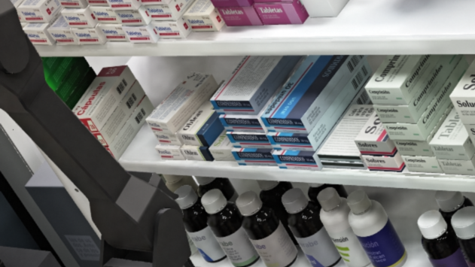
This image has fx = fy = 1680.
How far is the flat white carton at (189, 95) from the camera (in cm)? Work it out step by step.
Physical size ≈ 10.6 cm
Edge pixels: (155, 131), (210, 74)
Apparent size = √((210 - 155)² + (131 - 74)²) = 79 px
Depth = focal length · physical size / apparent size = 1680 · 10.6 / 79 = 225.4 cm
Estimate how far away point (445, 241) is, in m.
2.06
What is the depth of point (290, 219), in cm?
220.4
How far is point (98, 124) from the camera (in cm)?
224.7
